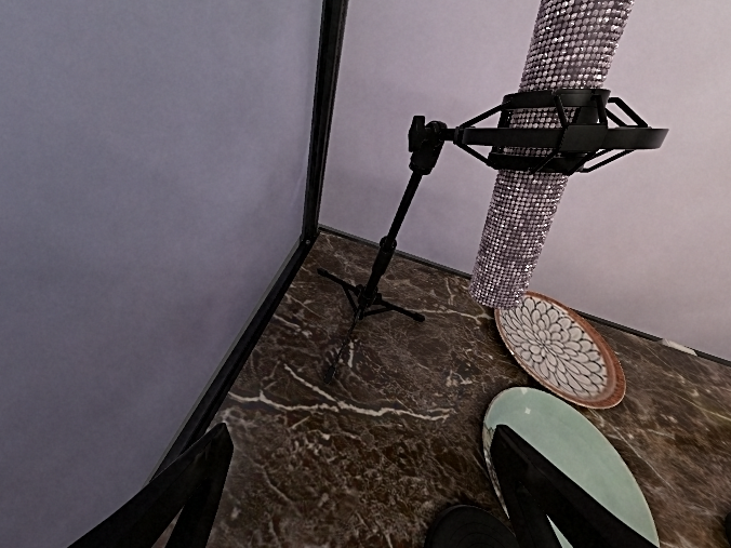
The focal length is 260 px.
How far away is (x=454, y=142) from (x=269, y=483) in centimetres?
35.2

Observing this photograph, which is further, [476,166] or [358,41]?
[476,166]

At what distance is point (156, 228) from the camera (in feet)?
0.56

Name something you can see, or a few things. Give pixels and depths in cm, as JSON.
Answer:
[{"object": "white petal patterned plate", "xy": [548, 341], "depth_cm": 49.8}]

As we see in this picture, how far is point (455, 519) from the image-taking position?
0.28m

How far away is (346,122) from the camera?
0.44m

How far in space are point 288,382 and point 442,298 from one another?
31.3 cm

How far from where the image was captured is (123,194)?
0.14 metres

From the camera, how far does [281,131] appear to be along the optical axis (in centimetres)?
31.2

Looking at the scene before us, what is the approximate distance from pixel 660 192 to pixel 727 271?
21.5cm

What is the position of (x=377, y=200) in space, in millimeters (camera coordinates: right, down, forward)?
(21, -149, 525)

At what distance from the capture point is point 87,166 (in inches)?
4.59

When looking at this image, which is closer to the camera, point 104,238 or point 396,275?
point 104,238

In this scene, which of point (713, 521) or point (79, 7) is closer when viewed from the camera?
point (79, 7)

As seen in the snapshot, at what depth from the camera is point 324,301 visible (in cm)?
43.6

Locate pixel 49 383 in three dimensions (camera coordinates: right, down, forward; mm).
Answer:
(-172, 59, 132)

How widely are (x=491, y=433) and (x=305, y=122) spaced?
49.5 centimetres

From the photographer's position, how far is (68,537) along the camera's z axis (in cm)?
18.2
